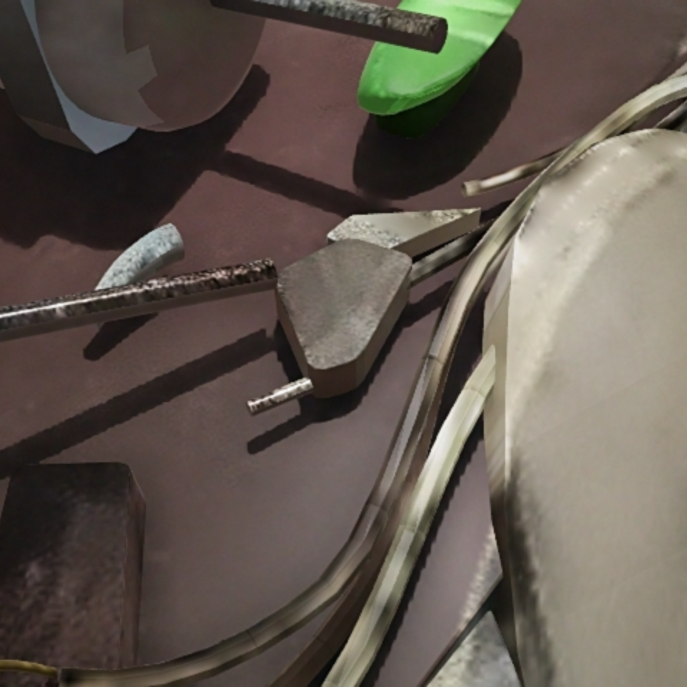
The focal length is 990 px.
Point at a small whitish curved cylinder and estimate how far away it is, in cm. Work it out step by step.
Location: (148, 252)
Endpoints: (98, 282), (181, 237)
Apparent span = sqrt((181 - 98)^2 + (282 - 237)^2) = 94 px
Physical span ≈ 2.4 cm
Depth = focal length * physical span / apparent span = 990 * 2.4 / 94 = 25.3 cm
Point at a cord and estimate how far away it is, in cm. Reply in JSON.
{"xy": [440, 454], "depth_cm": 21.1}
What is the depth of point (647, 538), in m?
0.193
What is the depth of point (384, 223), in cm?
25.5
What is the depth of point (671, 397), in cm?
20.1
